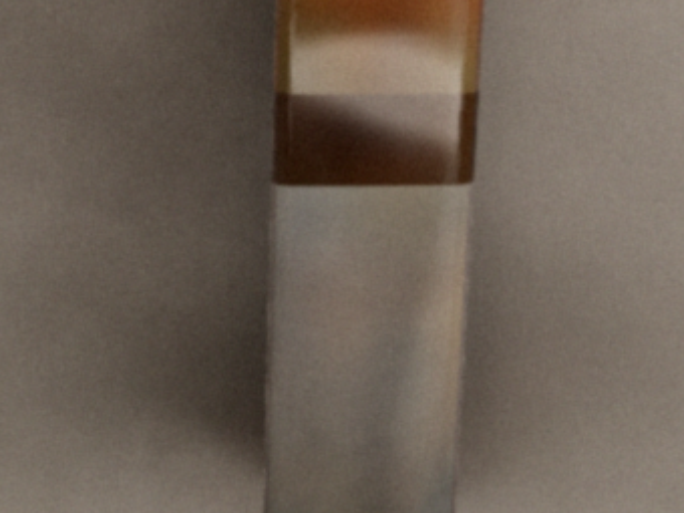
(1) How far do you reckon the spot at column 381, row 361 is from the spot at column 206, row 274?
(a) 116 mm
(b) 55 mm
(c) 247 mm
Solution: (b) 55 mm
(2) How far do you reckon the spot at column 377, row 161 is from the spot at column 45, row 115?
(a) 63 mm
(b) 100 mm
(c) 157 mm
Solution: (a) 63 mm
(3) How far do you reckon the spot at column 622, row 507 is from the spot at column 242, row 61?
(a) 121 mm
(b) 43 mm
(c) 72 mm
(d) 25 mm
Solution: (c) 72 mm
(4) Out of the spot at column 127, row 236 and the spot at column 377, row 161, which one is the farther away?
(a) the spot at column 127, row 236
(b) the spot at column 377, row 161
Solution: (a) the spot at column 127, row 236
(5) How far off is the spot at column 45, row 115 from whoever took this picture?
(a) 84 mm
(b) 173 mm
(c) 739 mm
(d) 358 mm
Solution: (b) 173 mm
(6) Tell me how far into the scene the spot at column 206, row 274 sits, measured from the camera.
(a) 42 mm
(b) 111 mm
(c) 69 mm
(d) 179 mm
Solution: (d) 179 mm
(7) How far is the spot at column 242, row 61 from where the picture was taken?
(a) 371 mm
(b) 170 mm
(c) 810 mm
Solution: (b) 170 mm
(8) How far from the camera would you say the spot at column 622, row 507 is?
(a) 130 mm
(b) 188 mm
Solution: (b) 188 mm
